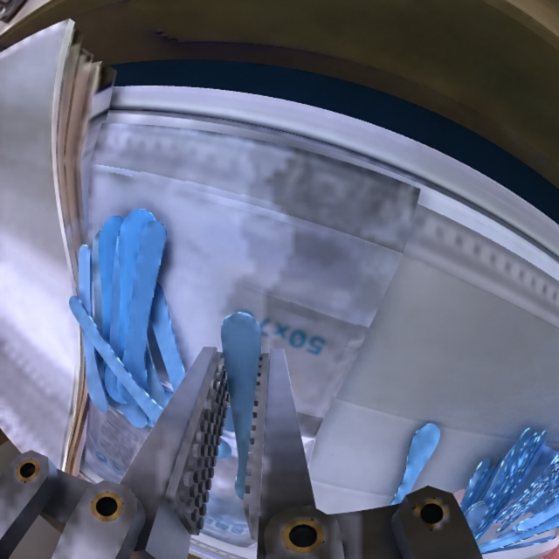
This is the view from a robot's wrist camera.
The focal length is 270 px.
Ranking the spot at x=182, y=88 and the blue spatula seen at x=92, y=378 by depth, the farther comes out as the blue spatula seen at x=92, y=378.
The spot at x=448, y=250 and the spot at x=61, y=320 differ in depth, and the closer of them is the spot at x=448, y=250.
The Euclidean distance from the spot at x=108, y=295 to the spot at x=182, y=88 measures 116 millimeters.
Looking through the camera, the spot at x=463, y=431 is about 148 millimeters away.
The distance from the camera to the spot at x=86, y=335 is 139 millimeters.
